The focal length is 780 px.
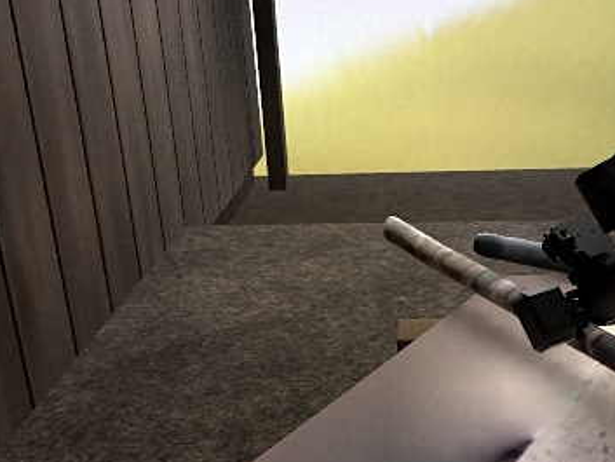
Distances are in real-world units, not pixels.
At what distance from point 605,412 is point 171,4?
1.905m

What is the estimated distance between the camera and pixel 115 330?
1814 millimetres

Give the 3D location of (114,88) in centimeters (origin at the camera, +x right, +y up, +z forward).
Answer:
(-47.5, 35.2, 191.1)

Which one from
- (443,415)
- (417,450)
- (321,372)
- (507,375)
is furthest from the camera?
(321,372)

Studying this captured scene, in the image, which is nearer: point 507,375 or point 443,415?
point 443,415

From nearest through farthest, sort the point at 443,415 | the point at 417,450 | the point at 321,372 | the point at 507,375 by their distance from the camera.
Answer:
the point at 417,450 < the point at 443,415 < the point at 507,375 < the point at 321,372

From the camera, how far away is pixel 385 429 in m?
0.804

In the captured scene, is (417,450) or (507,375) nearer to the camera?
(417,450)

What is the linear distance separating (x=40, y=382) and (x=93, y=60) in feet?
2.410

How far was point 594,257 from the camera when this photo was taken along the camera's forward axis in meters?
0.771

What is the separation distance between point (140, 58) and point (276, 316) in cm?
80.5

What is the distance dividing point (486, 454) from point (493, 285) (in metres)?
0.262

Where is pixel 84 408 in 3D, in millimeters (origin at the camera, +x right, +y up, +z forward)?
(-428, -341, 1514)

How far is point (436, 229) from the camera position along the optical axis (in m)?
2.271

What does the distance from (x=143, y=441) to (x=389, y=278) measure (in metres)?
0.804

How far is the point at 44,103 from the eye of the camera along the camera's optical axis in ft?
5.151

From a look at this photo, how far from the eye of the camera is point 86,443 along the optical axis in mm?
1407

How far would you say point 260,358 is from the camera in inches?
64.72

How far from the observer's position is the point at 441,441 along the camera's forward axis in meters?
0.778

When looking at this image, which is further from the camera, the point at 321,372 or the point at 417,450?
the point at 321,372

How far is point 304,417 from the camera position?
143.1cm

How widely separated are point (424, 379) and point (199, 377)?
2.612 ft

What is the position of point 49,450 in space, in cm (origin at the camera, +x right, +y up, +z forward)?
(-45.5, -38.8, 139.6)
